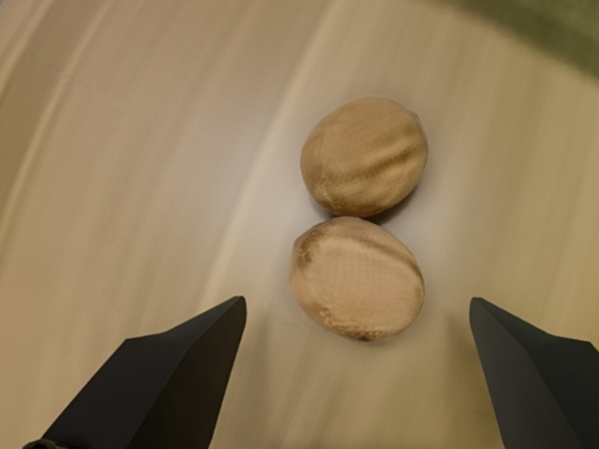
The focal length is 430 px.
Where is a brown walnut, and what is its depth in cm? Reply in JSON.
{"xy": [343, 270], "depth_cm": 9.8}
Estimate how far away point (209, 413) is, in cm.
6.7
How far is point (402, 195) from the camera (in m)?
0.114
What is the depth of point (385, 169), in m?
0.104
